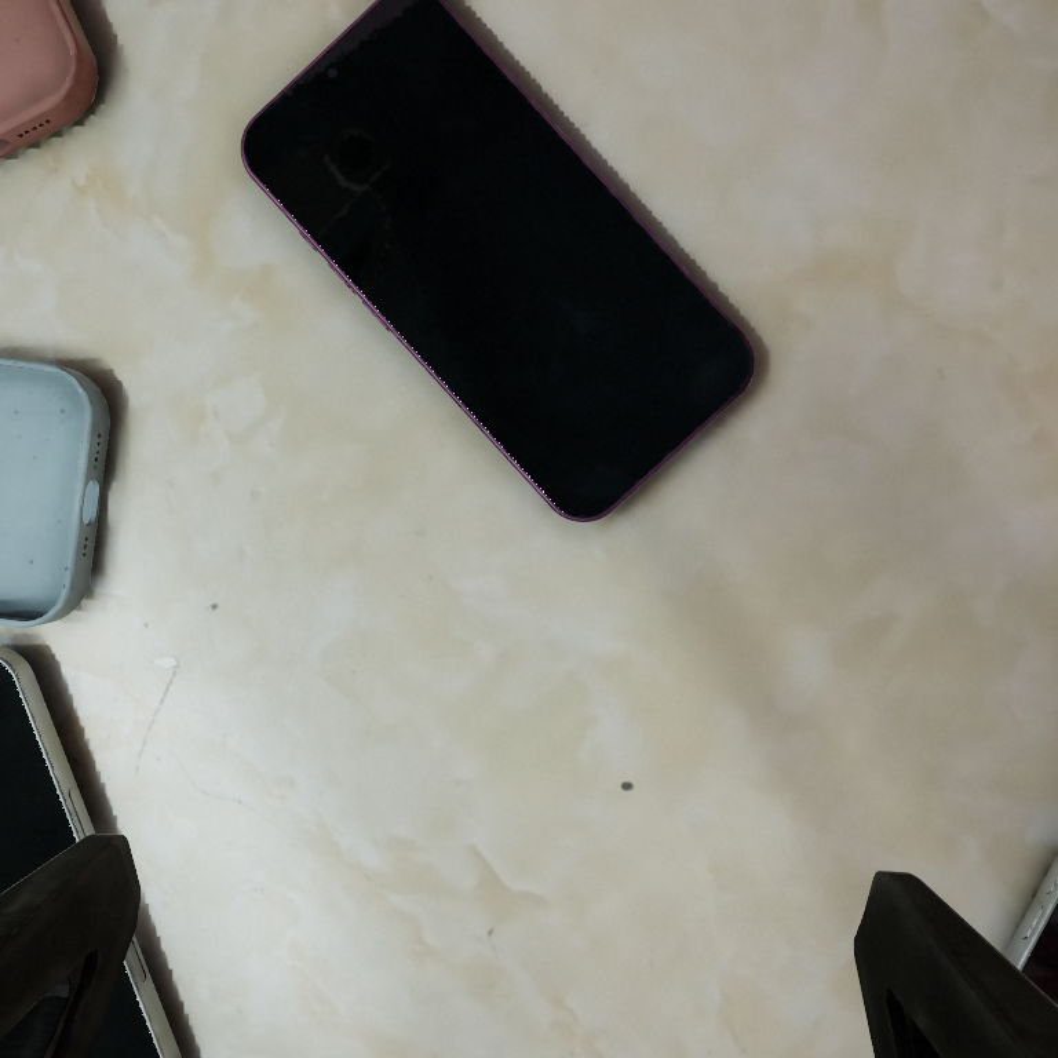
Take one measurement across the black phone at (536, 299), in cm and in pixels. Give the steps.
Real size: about 14.7 cm
Edges: (317, 57), (676, 453)
Size in pixels = sqrt((676 - 317)^2 + (453 - 57)^2) = 535 px
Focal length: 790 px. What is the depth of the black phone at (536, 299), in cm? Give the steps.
Distance from the camera = focal length * real size / size in pixels = 790 * 14.7 / 535 = 21.7 cm
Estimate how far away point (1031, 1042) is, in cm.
6.8
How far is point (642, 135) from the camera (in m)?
0.23
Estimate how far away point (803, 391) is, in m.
0.23
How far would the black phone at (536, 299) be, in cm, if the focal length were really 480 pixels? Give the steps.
Distance from the camera = focal length * real size / size in pixels = 480 * 14.7 / 535 = 13.2 cm
